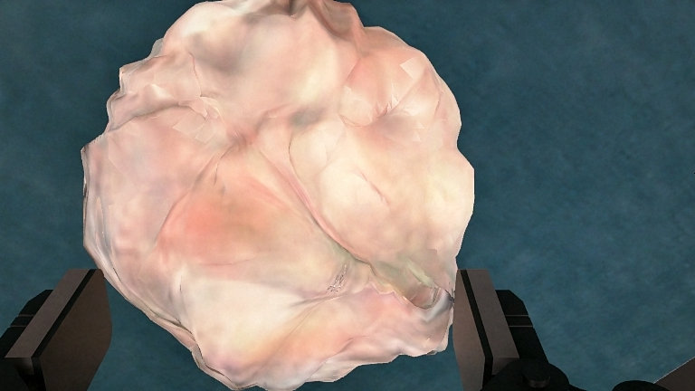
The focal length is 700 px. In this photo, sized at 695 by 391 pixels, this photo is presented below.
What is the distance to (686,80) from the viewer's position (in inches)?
10.25

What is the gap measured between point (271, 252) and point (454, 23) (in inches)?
4.54

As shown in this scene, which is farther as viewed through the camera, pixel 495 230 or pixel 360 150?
pixel 495 230

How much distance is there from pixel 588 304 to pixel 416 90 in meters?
0.153

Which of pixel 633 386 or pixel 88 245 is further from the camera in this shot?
pixel 88 245

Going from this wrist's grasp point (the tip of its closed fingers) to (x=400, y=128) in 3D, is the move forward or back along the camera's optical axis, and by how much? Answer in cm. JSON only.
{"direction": "forward", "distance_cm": 2.3}

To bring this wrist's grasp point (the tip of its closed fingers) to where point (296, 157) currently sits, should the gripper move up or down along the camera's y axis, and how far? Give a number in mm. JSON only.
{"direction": "up", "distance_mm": 34}

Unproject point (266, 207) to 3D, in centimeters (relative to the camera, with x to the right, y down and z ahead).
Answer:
(-2.2, 0.3, 18.8)

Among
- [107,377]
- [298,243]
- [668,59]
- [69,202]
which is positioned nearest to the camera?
[298,243]

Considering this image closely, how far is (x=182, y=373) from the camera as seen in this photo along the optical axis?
313mm

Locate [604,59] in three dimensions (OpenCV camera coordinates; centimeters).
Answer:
(9.4, -5.0, 25.7)

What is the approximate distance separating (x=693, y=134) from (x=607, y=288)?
7.2 centimetres

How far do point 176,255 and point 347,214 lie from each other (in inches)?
1.92

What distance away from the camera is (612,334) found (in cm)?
30.7

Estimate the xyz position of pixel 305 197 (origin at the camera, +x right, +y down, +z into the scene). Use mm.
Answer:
(-11, 1, 190)

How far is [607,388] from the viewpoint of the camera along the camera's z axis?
0.319 meters

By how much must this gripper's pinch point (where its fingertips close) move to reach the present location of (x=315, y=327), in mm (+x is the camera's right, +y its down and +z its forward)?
(7, 17, 37)

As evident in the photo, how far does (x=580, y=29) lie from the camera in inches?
9.93

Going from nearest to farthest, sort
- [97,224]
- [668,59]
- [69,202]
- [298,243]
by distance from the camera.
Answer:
[298,243] → [97,224] → [668,59] → [69,202]

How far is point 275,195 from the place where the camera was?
18.6 cm

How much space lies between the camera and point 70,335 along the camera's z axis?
149 millimetres

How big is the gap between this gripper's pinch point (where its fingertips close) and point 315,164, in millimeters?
36

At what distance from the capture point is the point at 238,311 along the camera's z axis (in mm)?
213

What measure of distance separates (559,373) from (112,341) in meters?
0.229

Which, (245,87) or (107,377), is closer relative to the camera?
(245,87)

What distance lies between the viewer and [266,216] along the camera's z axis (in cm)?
18.7

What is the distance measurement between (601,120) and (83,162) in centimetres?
18.6
